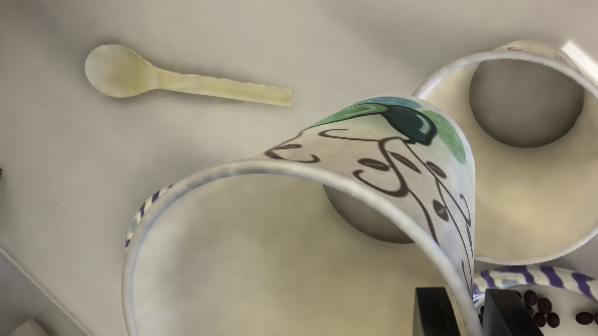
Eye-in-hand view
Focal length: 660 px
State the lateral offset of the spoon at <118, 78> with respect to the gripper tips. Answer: left by 18.1 centimeters
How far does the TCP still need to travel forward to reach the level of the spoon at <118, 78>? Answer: around 29.0 centimeters
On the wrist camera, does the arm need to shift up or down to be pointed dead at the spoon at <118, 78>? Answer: up
